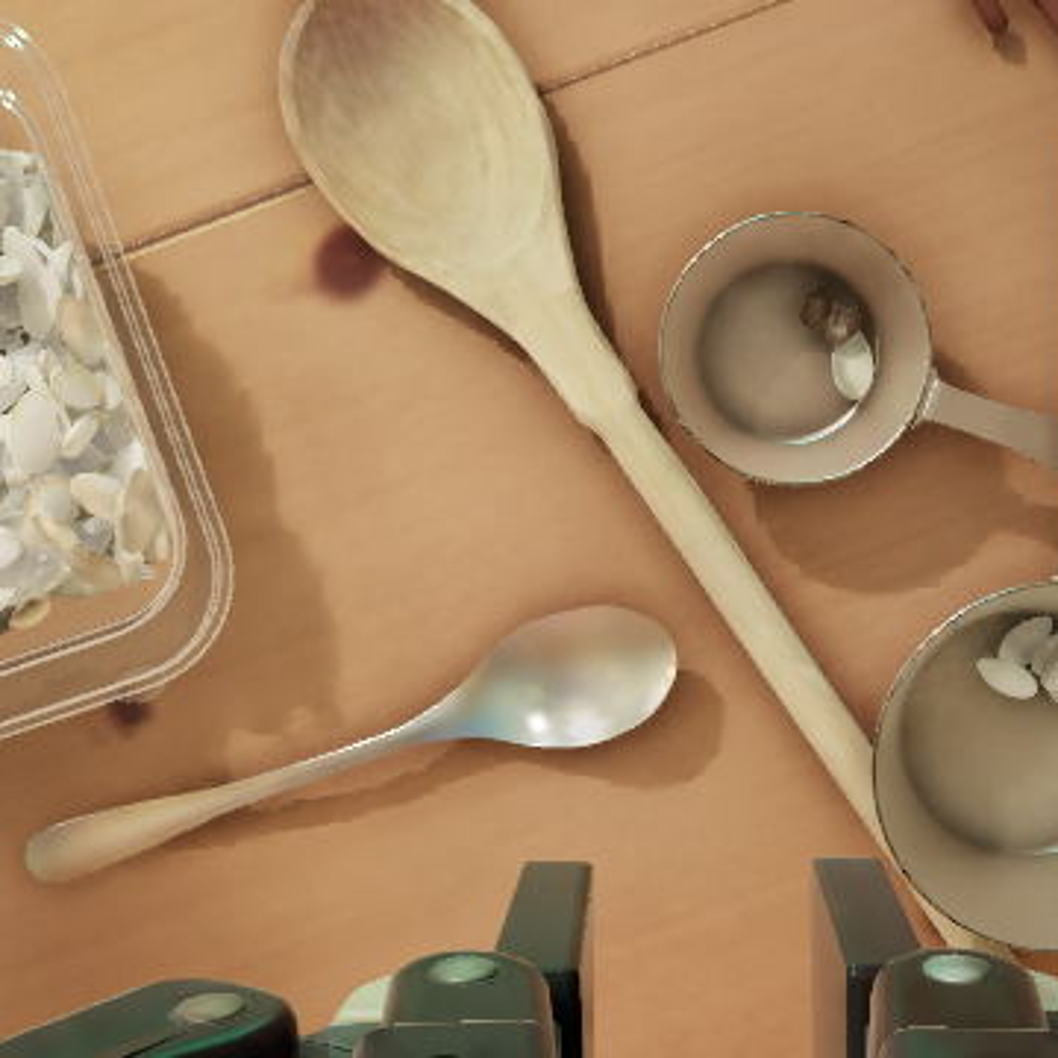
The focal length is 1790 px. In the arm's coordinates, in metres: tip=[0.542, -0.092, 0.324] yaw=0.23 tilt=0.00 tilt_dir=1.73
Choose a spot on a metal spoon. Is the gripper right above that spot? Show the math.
Metal spoon: at (527, 703)
Spot straight below the gripper: (674, 609)
Error right in the picture ≈ -0.035 m
Error up in the picture ≈ -0.023 m
Picture right, in the arm's axes = (cos(yaw), sin(yaw)) = (cos(0.23), sin(0.23)) = (0.974, 0.228)
Picture up, in the arm's axes = (-sin(yaw), cos(yaw)) = (-0.228, 0.974)
Move = error right × picture right + error up × picture up = -0.035 × (0.974, 0.228) + (-0.023) × (-0.228, 0.974) = (-0.029, -0.030) m
Target = tip + move = (0.542, -0.092) + (-0.029, -0.030) = (0.513, -0.122) m
Length of the move = √((-0.029)² + (-0.030)²) = 0.042 m
Lined up (within 0.02 m)? 0.042 ≥ 0.02, so no
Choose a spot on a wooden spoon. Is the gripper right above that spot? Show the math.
Wooden spoon: at (409, 83)
Spot straight below the gripper: (674, 609)
Error right in the picture ≈ -0.062 m
Error up in the picture ≈ 0.124 m
Picture right, in the arm's axes = (cos(yaw), sin(yaw)) = (cos(0.23), sin(0.23)) = (0.974, 0.228)
Picture up, in the arm's axes = (-sin(yaw), cos(yaw)) = (-0.228, 0.974)
Move = error right × picture right + error up × picture up = -0.062 × (0.974, 0.228) + 0.124 × (-0.228, 0.974) = (-0.089, 0.107) m
Target = tip + move = (0.542, -0.092) + (-0.089, 0.107) = (0.453, 0.015) m
Length of the move = √((-0.089)² + 0.107²) = 0.139 m
Lined up (within 0.02 m)? 0.139 ≥ 0.02, so no
